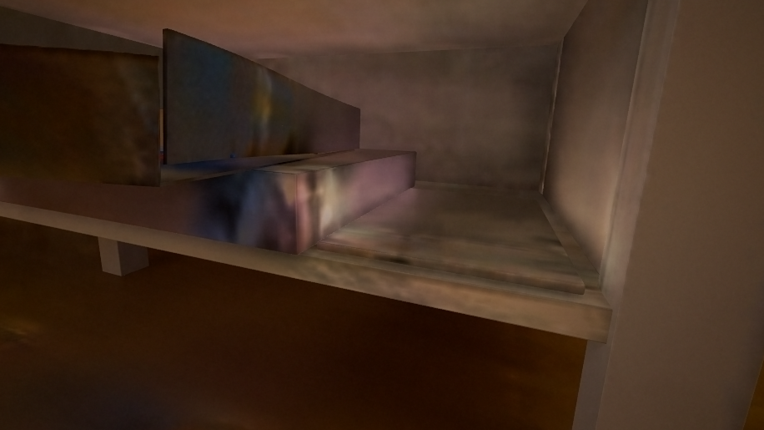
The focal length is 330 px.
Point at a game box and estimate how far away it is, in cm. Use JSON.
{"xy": [114, 123], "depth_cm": 11.4}
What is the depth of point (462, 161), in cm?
45.8
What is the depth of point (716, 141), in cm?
11.0
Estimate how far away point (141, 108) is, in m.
0.112
